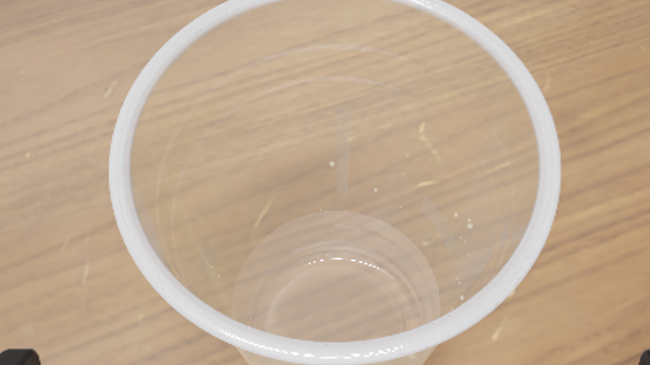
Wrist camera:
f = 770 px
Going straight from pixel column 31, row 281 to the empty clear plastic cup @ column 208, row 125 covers 12.3cm.
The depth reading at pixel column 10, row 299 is 27.8cm.
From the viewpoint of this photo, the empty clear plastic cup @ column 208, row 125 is 20.0cm away.
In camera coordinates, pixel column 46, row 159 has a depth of 30.7cm.
